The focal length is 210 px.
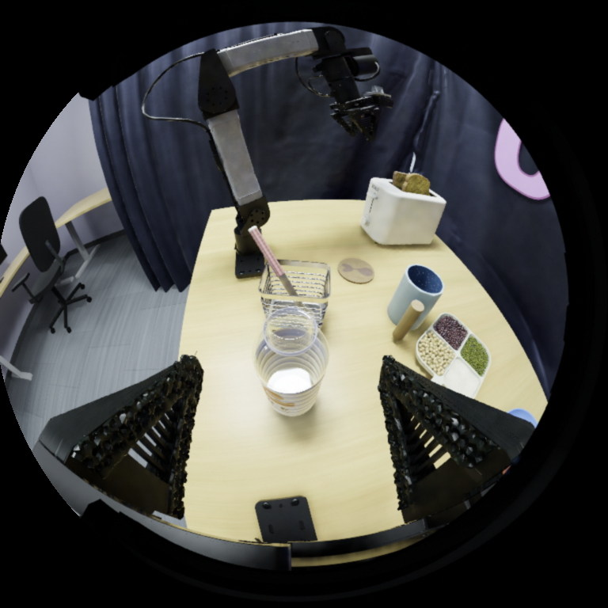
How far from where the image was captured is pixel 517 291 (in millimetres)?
491

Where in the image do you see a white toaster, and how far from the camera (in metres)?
(393, 225), 0.514 metres

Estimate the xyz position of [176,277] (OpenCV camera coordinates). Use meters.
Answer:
(-0.903, -0.187, 1.316)

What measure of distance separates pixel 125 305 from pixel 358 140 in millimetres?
1933

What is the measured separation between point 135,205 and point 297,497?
148.5 centimetres

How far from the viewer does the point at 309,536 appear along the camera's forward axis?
15.6 cm

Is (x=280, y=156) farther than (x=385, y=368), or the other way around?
(x=280, y=156)

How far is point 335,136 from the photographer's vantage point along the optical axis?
2.368 ft

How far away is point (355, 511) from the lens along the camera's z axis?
0.189 meters

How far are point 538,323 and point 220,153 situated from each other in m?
1.000

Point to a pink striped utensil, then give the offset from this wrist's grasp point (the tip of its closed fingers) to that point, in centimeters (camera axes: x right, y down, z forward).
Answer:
(277, 271), offset (-3.6, -8.3, 24.2)

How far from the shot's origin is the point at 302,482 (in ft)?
0.724

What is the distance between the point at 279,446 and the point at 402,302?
313mm

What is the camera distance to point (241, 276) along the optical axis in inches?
17.92

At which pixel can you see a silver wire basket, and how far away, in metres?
(317, 305), 0.419 metres

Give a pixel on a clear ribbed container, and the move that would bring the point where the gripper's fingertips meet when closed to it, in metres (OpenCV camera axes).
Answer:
(282, 347), offset (-0.009, 0.000, 0.053)

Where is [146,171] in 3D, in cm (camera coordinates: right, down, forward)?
(-84.8, -71.6, 77.2)

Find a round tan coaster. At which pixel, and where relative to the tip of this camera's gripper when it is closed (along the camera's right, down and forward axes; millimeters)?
[347, 267], offset (112, -119, 400)

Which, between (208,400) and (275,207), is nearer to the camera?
(208,400)

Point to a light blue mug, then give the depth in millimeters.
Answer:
[412, 297], 333 millimeters

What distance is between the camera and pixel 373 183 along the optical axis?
1.663 feet

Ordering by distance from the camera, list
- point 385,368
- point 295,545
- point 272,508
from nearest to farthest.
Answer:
point 295,545
point 385,368
point 272,508

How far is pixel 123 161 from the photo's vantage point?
685 mm
